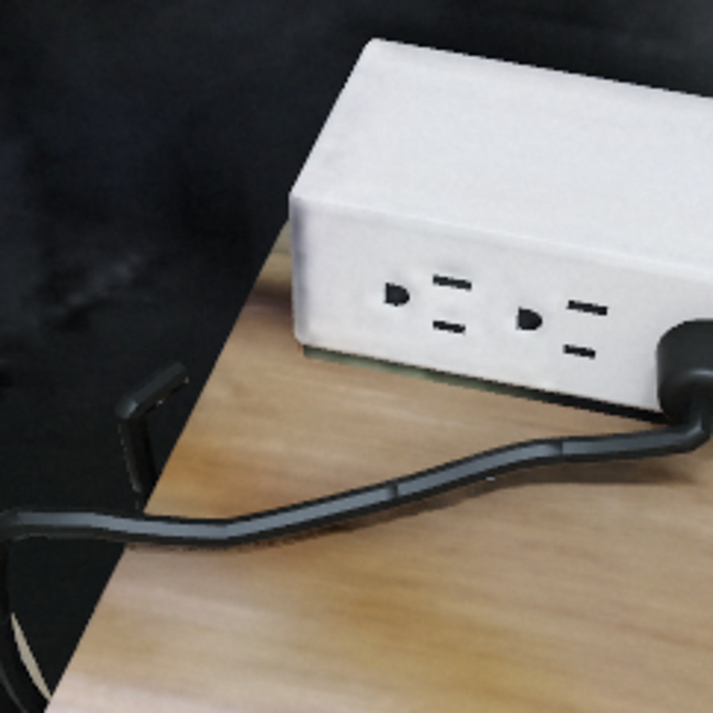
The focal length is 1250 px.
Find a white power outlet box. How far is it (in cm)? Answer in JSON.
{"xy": [629, 213], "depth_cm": 26.8}
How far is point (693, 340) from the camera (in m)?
0.263
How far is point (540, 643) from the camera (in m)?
0.251
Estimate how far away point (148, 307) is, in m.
0.394
